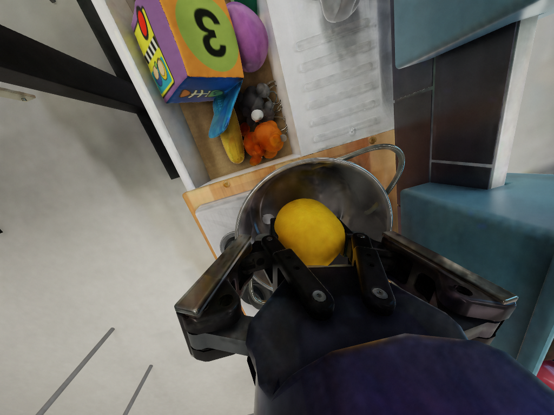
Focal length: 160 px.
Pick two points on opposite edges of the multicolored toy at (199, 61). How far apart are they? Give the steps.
True size ≈ 10.7 cm
Endpoints: (152, 76), (238, 49)
Size in the image = √((238 − 152)² + (76 − 49)²) = 90 px
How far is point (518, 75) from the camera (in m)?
0.100
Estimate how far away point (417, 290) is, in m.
0.097
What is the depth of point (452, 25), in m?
0.091
